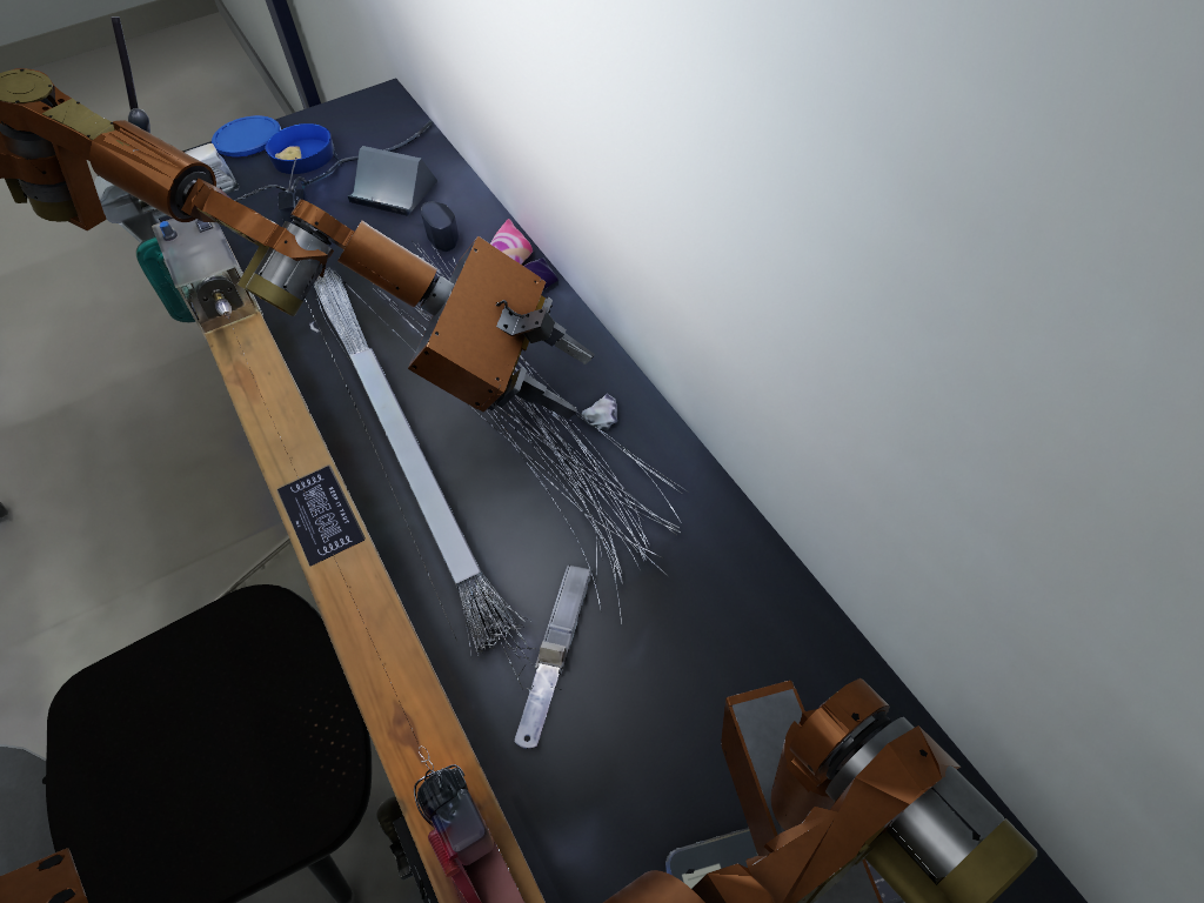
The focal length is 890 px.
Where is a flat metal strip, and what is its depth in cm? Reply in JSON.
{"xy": [567, 608], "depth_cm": 80.5}
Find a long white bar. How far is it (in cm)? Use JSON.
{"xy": [398, 429], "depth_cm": 93.0}
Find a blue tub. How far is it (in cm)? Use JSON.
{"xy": [314, 140], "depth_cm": 129.9}
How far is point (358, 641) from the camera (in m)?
0.748
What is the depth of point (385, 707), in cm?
71.1
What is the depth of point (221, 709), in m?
1.153
